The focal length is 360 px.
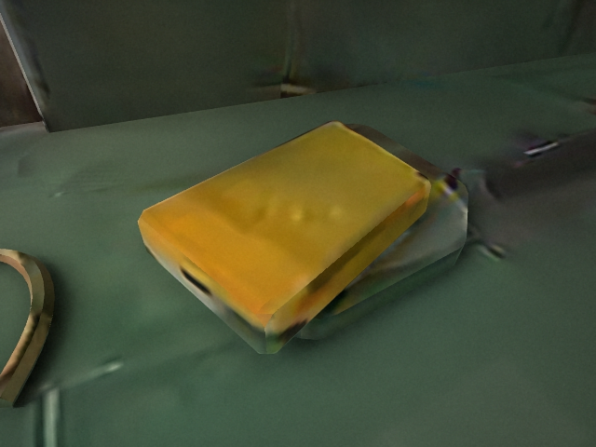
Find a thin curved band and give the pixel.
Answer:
(23, 264)

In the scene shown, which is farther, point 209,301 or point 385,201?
point 385,201

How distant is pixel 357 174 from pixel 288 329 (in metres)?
0.080

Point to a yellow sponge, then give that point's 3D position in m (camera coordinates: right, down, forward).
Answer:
(288, 252), at (-0.003, 0.010, 0.122)

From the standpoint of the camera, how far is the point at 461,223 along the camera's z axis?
0.175 meters

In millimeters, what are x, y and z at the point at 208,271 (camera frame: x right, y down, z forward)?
(-28, 15, 115)

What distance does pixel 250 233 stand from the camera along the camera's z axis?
12.8cm

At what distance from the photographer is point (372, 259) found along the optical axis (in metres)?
0.143

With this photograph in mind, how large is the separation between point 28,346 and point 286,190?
0.104 meters

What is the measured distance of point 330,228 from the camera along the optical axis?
13.2cm

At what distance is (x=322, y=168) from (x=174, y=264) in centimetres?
7.7

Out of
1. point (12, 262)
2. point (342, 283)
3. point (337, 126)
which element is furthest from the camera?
point (337, 126)

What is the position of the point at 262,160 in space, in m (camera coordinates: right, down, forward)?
(-0.016, -0.029, 0.166)

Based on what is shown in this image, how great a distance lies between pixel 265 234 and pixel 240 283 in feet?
0.078

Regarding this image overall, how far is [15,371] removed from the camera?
11.4 centimetres

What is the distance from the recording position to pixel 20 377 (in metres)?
0.114

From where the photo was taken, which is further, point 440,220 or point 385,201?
point 440,220

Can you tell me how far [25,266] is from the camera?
0.146 m

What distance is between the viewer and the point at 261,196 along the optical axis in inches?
5.70
